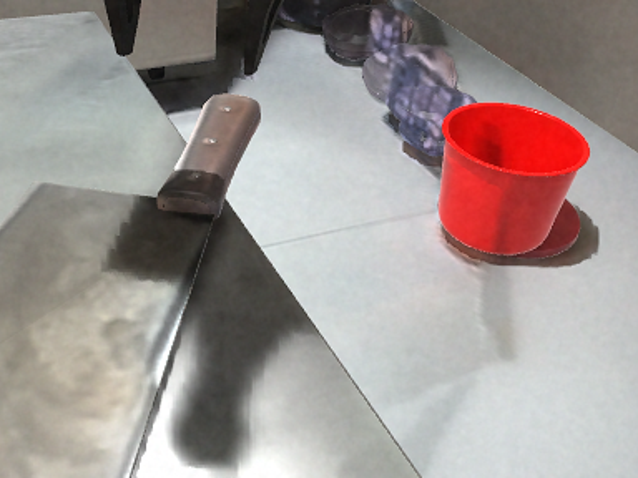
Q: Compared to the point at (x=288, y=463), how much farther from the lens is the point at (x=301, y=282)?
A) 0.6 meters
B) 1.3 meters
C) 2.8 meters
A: B
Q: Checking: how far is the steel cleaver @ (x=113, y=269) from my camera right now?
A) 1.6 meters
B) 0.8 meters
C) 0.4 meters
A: C
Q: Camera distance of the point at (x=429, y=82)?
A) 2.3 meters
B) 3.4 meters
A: A
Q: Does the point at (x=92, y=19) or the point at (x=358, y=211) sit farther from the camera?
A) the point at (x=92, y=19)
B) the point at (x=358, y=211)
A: B
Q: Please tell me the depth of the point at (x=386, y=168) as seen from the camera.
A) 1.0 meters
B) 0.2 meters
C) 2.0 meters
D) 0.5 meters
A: C
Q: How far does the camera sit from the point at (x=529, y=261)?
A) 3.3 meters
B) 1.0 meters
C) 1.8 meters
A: C
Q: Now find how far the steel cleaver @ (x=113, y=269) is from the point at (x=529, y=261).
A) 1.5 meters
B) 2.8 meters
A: A
